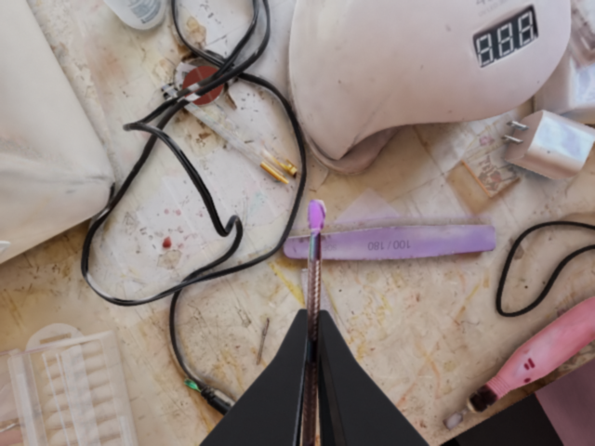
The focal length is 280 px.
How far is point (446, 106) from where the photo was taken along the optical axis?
0.163 m

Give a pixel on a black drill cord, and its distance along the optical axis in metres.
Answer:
(519, 238), 0.235 metres

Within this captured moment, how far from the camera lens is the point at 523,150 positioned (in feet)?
0.715

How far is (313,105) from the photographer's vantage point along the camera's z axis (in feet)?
0.668

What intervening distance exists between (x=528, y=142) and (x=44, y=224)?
0.353 meters

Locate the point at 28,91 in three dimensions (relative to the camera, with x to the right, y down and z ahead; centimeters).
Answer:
(-17.0, -8.3, 17.5)

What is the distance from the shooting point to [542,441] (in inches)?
26.15

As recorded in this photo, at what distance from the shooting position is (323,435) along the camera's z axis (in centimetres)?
8.2

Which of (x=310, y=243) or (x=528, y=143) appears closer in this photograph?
(x=310, y=243)

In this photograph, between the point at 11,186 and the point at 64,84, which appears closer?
the point at 11,186

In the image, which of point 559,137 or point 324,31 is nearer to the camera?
point 324,31

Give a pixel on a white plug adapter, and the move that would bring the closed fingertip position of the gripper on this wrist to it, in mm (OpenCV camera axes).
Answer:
[538, 146], offset (178, -97, 104)

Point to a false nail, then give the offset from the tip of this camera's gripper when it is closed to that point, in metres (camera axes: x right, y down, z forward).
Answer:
(100, 377), offset (-0.167, 0.089, 0.120)

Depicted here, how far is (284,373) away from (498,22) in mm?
192

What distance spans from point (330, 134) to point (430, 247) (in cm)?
12.2

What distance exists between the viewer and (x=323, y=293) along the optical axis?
9.28 inches

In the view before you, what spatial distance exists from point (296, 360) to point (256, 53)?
9.39 inches

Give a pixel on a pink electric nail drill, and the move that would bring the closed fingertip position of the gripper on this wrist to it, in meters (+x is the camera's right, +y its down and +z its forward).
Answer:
[549,351], offset (0.190, 0.062, 0.108)

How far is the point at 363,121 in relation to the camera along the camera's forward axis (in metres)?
0.183

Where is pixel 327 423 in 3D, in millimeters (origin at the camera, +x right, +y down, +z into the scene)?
(9, 60, 84)

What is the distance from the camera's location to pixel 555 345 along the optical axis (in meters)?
0.217
